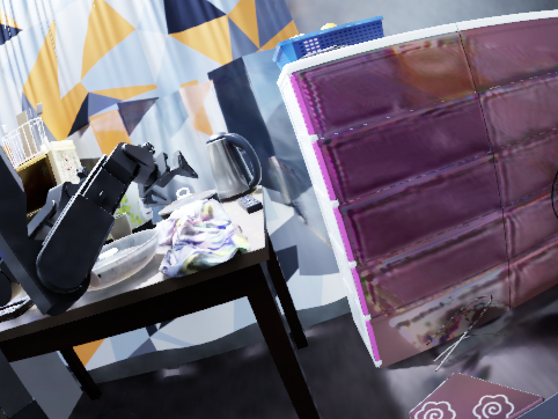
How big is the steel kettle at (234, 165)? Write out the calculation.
Physical size ≈ 21.2 cm
Edges: (227, 133), (241, 191)
Size in the image = √((241 - 227)² + (191 - 133)²) = 60 px
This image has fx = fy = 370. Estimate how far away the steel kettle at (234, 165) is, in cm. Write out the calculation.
Distance = focal length × physical size / size in the image = 370 × 21.2 / 60 = 130.7 cm
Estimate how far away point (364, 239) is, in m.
1.114
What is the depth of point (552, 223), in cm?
111.9
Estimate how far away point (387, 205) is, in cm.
108.9
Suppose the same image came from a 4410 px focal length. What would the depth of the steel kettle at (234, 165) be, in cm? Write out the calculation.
Distance = focal length × physical size / size in the image = 4410 × 21.2 / 60 = 1558.2 cm
